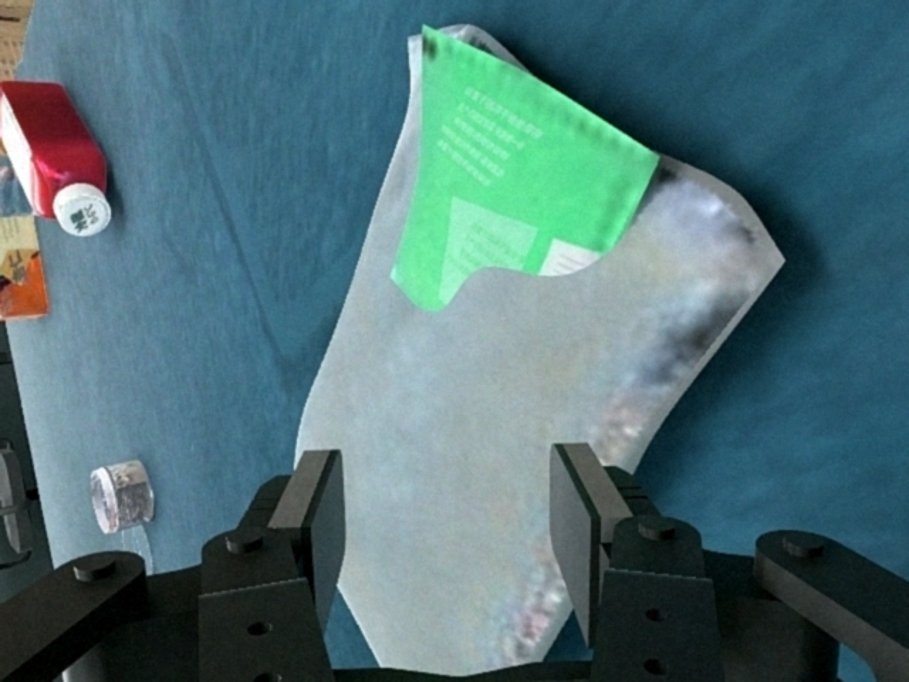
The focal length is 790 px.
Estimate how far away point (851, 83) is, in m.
0.184
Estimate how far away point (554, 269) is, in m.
0.231
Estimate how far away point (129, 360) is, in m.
0.711
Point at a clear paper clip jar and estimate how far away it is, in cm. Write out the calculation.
Position in the image: (134, 495)
Edges: (116, 464), (130, 528)
Size in the image = √((130 - 116)² + (528 - 464)²) = 66 px
True size ≈ 5.8 cm
Depth = focal length × true size / size in the image = 790 × 5.8 / 66 = 69.4 cm
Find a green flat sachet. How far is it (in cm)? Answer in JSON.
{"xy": [546, 210], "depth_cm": 22.9}
